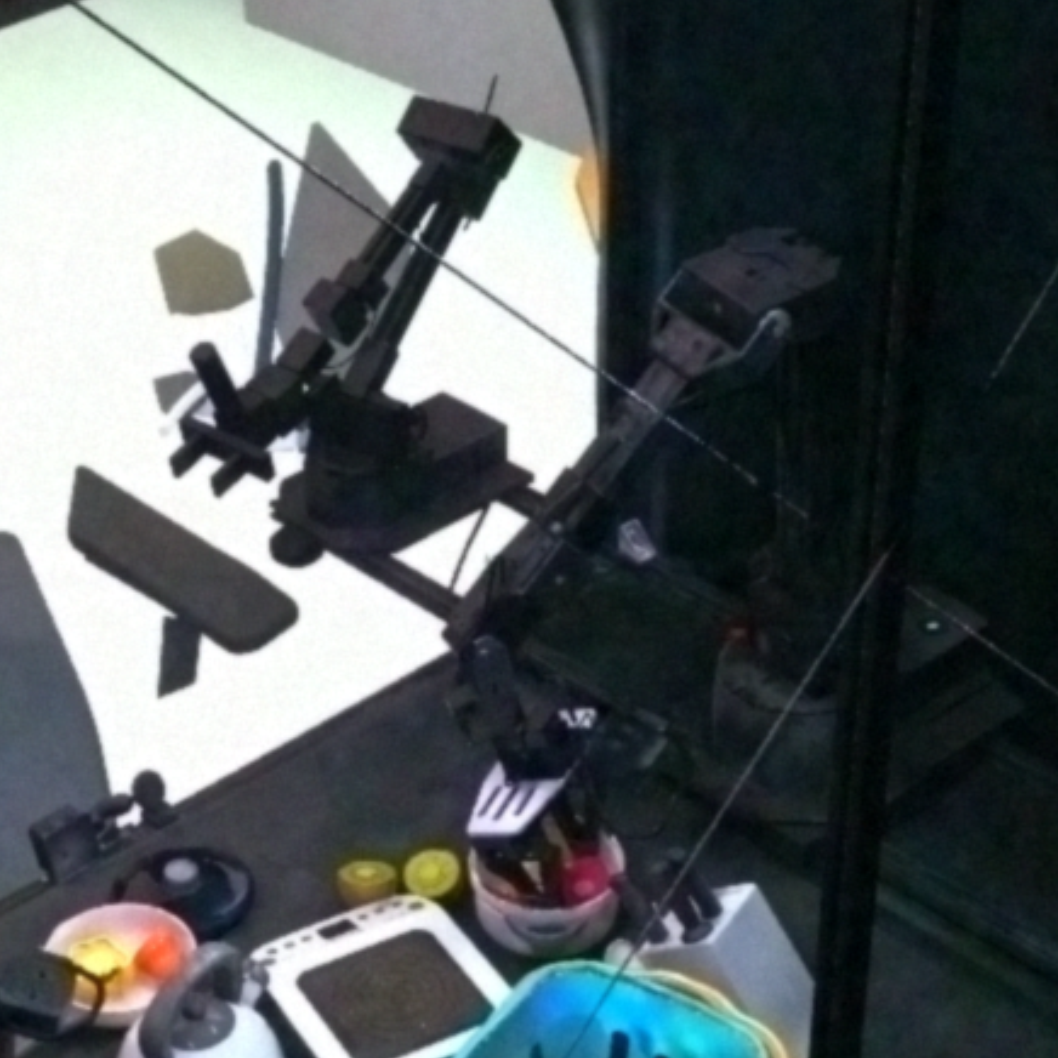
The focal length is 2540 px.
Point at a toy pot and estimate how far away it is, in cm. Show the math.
Location: (535, 937)
Endpoints: (475, 894), (606, 934)
Apparent span = sqrt((606 - 475)^2 + (934 - 894)^2) = 137 px
Actual span ≈ 10.3 cm
Depth = focal length * actual span / apparent span = 2540 * 10.3 / 137 = 191.0 cm
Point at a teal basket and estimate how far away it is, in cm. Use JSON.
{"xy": [636, 1008], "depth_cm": 170.0}
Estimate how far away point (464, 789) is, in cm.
207.7
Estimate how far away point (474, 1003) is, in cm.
182.9
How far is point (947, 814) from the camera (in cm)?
200.2
